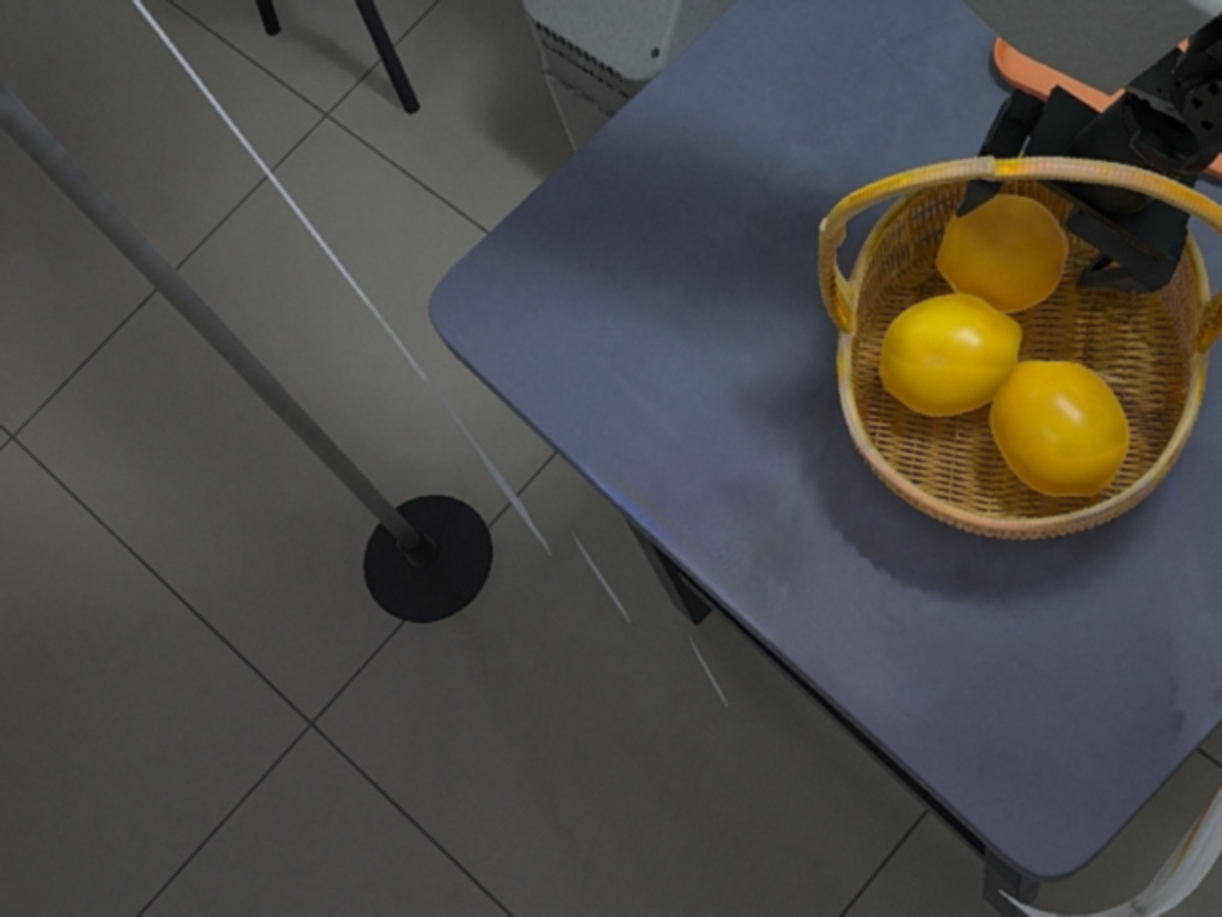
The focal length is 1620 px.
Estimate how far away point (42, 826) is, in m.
1.908
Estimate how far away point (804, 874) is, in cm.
171.1
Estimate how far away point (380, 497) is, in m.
1.751
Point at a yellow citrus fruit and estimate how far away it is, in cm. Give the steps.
Position in the image: (1083, 449)
Edge pixels: (991, 428), (1128, 428)
Size in the image = 1128 − 991 = 137 px
True size ≈ 8.1 cm
Depth = focal length × true size / size in the image = 1620 × 8.1 / 137 = 95.8 cm
